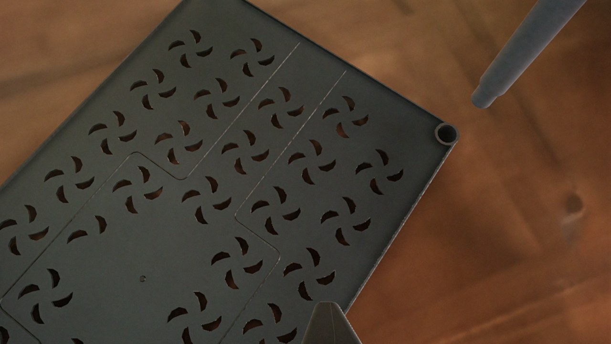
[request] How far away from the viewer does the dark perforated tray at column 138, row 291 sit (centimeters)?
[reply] about 27.0 centimeters
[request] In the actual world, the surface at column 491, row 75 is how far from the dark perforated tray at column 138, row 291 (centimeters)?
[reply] about 23.5 centimeters
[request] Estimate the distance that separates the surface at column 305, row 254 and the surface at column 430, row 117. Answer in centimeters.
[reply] about 12.7 centimeters
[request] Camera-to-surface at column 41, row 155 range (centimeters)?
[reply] about 29.6 centimeters
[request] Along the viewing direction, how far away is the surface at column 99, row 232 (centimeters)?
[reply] about 28.1 centimeters
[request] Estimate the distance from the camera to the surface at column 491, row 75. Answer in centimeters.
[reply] about 24.5 centimeters
